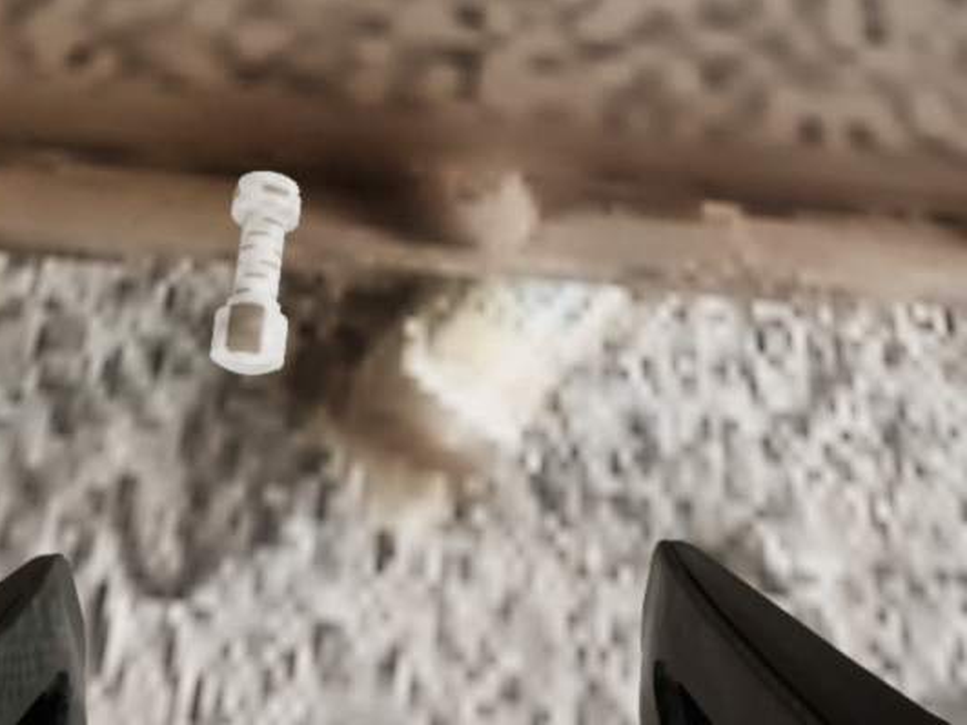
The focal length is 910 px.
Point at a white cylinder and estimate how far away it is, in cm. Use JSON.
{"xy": [244, 350], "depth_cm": 22.9}
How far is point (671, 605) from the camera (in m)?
0.09
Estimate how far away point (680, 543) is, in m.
0.10
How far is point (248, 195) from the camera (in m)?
0.24
